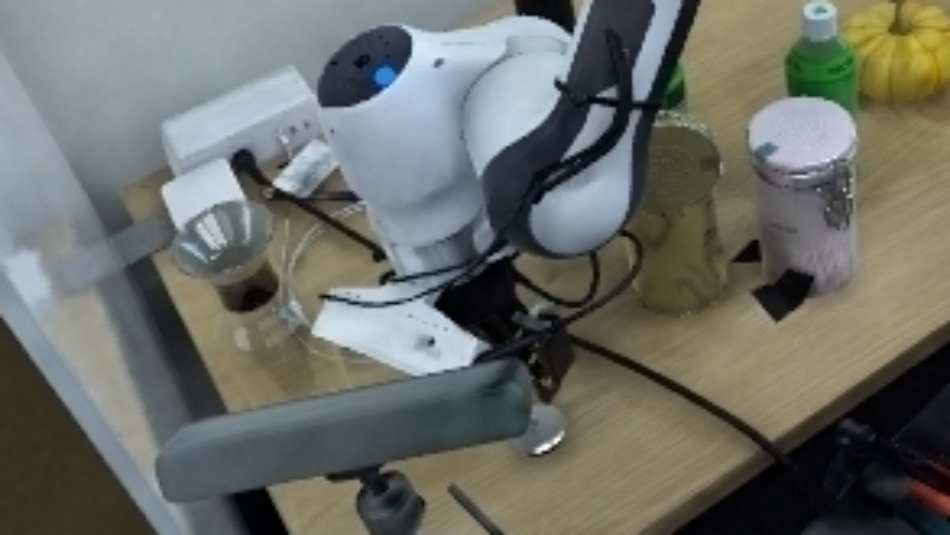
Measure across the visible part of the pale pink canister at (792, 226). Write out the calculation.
Actual size: about 20.0 cm
Opposite edges: (792, 97), (792, 310)
Apparent size = 310 - 97 = 213 px
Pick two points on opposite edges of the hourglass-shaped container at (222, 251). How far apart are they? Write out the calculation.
Actual size: about 6.0 cm
Opposite edges: (194, 265), (265, 230)
Apparent size = sqrt((265 - 194)^2 + (265 - 230)^2) = 79 px
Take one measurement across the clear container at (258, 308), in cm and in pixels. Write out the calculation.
Actual size: about 8.0 cm
Opposite edges: (214, 329), (307, 286)
Apparent size = sqrt((307 - 214)^2 + (329 - 286)^2) = 102 px
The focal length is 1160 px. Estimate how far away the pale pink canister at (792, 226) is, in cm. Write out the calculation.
Depth = focal length * actual size / apparent size = 1160 * 20.0 / 213 = 108.9 cm
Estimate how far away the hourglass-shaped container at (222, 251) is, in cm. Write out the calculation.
Depth = focal length * actual size / apparent size = 1160 * 6.0 / 79 = 88.1 cm
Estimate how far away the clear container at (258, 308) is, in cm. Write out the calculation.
Depth = focal length * actual size / apparent size = 1160 * 8.0 / 102 = 91.0 cm
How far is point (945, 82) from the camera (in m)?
1.230
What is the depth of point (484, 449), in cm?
100.4
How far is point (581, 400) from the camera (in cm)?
102.5
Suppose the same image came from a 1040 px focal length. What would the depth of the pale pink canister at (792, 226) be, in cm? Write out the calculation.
Depth = focal length * actual size / apparent size = 1040 * 20.0 / 213 = 97.7 cm
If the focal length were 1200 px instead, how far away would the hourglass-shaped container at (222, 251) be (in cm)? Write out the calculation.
Depth = focal length * actual size / apparent size = 1200 * 6.0 / 79 = 91.1 cm
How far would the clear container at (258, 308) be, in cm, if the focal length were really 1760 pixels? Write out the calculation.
Depth = focal length * actual size / apparent size = 1760 * 8.0 / 102 = 138.0 cm
